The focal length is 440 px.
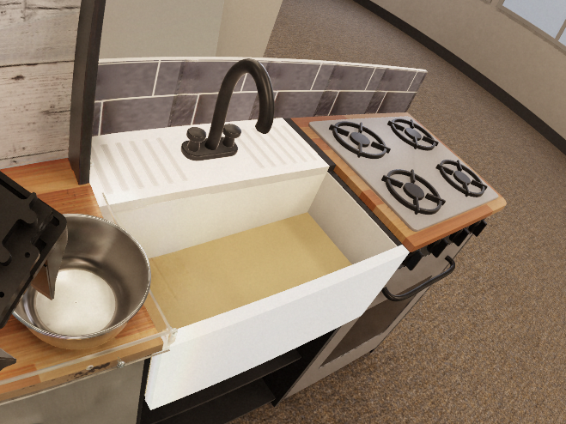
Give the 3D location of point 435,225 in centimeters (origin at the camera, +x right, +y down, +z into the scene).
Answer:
(21.2, 1.9, 58.5)

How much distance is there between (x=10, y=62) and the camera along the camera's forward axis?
0.331 meters

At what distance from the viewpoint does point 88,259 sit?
35.6 cm

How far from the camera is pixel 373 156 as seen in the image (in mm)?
647

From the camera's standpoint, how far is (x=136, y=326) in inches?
13.12

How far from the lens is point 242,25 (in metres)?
1.207

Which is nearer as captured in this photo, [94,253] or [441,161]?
[94,253]

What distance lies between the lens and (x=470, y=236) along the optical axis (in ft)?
2.564

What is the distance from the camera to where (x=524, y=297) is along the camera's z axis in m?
1.431

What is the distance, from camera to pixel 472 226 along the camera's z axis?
0.709 m

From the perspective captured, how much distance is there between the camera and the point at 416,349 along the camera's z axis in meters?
1.103

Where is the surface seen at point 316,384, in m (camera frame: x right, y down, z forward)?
(0.075, 0.390, 0.937)

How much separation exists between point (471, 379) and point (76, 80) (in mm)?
1163

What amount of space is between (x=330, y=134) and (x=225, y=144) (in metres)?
0.192

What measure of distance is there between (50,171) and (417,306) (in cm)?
107.7

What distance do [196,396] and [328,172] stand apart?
395 mm

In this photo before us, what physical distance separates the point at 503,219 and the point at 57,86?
1.878m

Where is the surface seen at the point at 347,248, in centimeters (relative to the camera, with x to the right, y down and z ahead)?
(9.0, 5.1, 60.9)

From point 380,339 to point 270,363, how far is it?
1.178 feet
